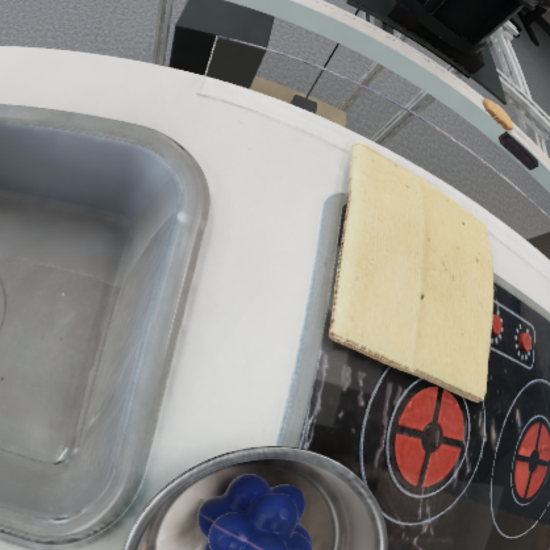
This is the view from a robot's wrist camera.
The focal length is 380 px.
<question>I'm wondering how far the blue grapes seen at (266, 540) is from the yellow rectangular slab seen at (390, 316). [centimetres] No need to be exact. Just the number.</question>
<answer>11</answer>
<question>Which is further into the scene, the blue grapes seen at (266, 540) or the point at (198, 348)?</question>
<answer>point at (198, 348)</answer>
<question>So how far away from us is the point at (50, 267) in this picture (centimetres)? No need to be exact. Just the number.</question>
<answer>19</answer>
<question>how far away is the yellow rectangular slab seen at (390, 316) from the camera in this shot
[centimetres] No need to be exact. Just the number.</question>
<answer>17</answer>
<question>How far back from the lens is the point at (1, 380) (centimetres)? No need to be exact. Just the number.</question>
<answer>16</answer>
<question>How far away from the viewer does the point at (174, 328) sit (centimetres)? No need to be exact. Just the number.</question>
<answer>14</answer>
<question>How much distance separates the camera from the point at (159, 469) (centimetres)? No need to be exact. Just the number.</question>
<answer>13</answer>
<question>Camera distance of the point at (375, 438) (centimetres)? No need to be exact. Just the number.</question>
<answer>16</answer>
